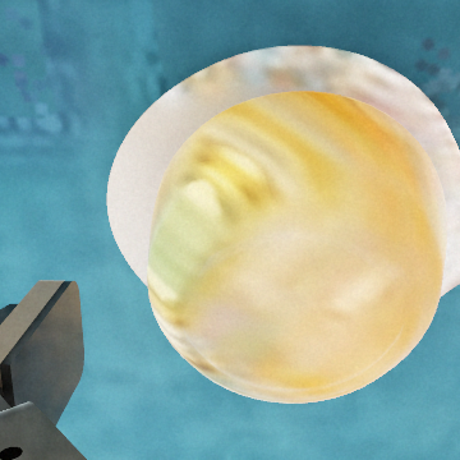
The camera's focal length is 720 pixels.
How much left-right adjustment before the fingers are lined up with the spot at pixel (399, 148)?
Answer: It comes to 26 millimetres right.
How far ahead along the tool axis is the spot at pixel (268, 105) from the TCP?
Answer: Roughly 24 millimetres.
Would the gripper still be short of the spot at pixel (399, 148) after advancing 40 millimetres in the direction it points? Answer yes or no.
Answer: no
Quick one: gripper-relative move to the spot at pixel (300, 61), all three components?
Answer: Looks like 4 millimetres right, 50 millimetres up and 34 millimetres forward.
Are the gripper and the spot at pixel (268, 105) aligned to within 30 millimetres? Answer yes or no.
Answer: no
